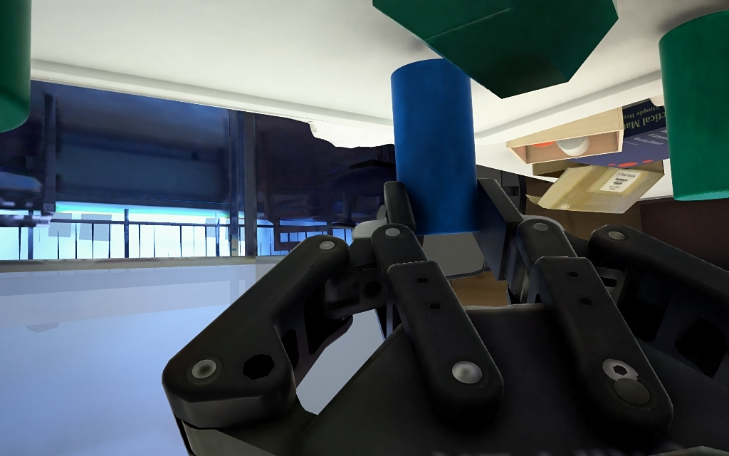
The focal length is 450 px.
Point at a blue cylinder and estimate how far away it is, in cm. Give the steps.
Position in the image: (448, 147)
Endpoints: (429, 59), (440, 234)
Size in the image = √((440 - 429)² + (234 - 59)²) = 175 px
Physical size ≈ 6.0 cm
Distance from the camera = focal length · physical size / size in the image = 450 · 6.0 / 175 = 15.4 cm
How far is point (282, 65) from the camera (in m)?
0.18
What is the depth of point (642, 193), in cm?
93.9
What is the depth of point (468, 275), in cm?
145.1
